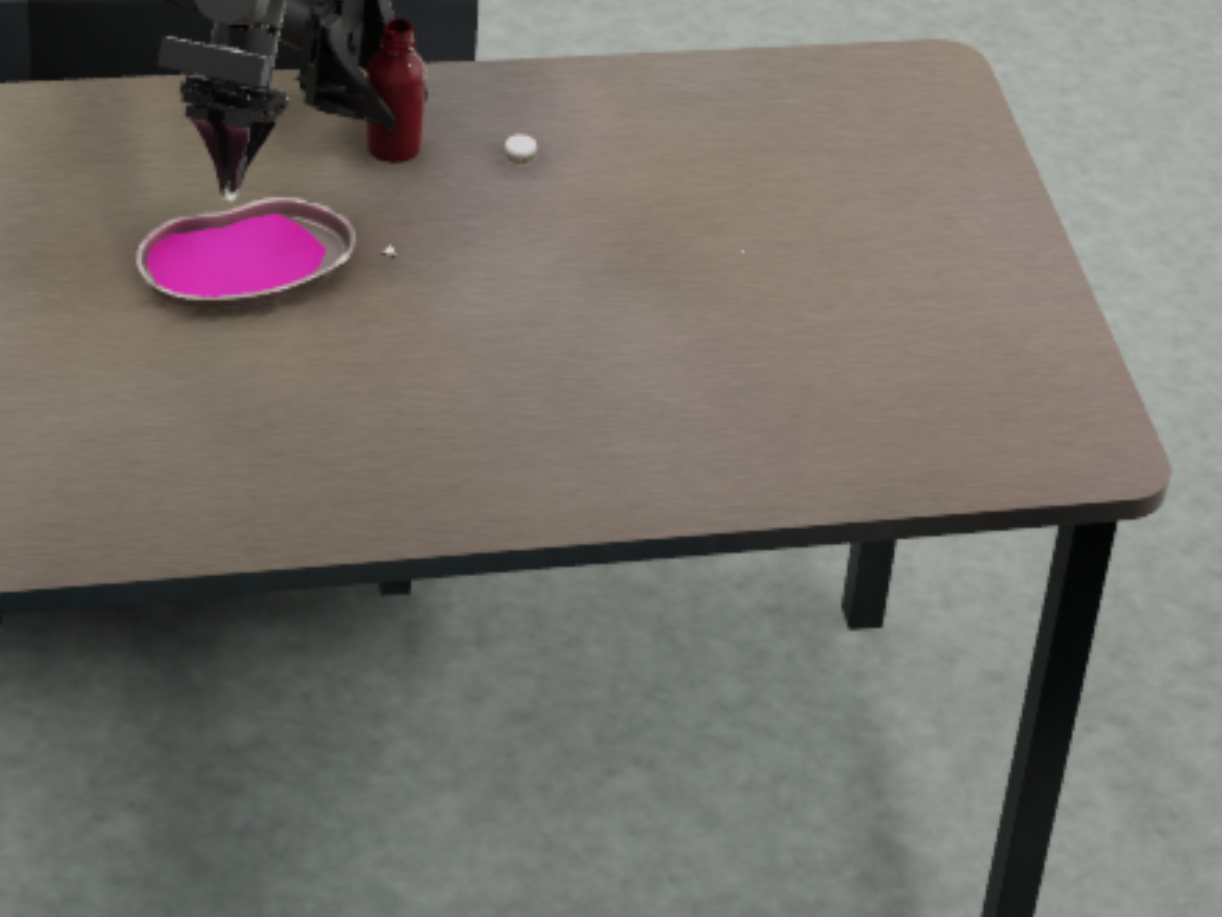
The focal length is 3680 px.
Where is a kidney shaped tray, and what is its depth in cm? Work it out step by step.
Location: (301, 212)
Edge pixels: (141, 276), (355, 232)
Apparent size = √((355 − 141)² + (276 − 232)²) = 218 px
True size ≈ 20.1 cm
Distance = focal length × true size / apparent size = 3680 × 20.1 / 218 = 339.3 cm
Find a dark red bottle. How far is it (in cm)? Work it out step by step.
Location: (392, 56)
Edge pixels: (395, 20), (395, 163)
Apparent size = 163 − 20 = 143 px
True size ≈ 14.0 cm
Distance = focal length × true size / apparent size = 3680 × 14.0 / 143 = 360.3 cm
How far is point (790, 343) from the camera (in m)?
3.33
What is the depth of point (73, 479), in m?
3.08
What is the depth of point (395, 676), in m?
3.99
